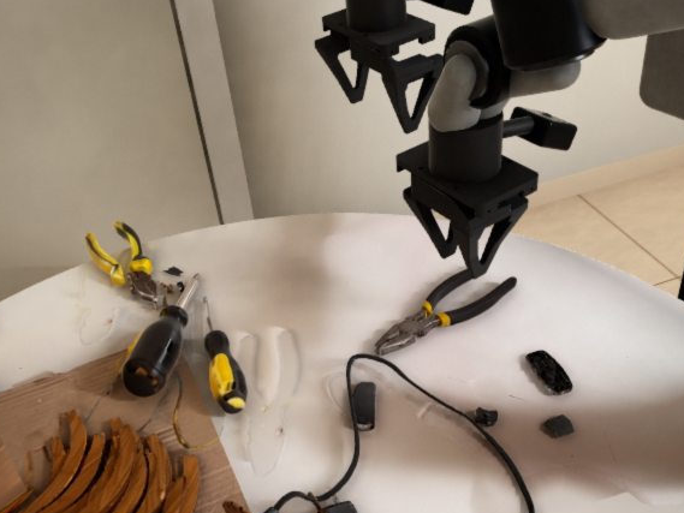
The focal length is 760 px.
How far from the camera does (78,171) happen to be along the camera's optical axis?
1.71m

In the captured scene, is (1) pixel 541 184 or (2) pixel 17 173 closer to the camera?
(2) pixel 17 173

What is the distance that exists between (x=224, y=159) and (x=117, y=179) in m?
0.25

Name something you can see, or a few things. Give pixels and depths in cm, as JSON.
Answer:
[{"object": "yellow handled cutting pliers", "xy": [148, 288], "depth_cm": 76.7}, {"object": "black cord", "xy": [507, 460], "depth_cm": 57.6}, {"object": "black handled pliers", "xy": [393, 344], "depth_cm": 67.9}, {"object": "dark grey block", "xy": [360, 395], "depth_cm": 63.6}, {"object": "curved brown strip", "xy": [91, 460], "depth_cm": 60.2}]

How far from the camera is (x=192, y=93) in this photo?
170.4cm

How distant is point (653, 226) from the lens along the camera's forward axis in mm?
2112

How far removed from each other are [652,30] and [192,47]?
4.377 feet

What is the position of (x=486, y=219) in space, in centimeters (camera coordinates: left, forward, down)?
(-11.1, 59.2, -2.9)

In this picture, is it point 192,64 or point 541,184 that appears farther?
point 541,184

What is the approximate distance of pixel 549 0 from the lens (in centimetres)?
44.7

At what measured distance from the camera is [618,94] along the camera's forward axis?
6.969 ft

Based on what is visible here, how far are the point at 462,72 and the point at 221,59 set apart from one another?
125.2cm

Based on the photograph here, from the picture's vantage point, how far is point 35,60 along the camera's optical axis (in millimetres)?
1550

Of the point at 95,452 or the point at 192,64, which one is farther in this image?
the point at 192,64

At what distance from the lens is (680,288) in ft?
3.50

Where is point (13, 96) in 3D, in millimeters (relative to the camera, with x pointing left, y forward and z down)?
(679, 1574, -331)

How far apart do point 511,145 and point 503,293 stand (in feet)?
4.75

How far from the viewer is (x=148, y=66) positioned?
5.365 ft
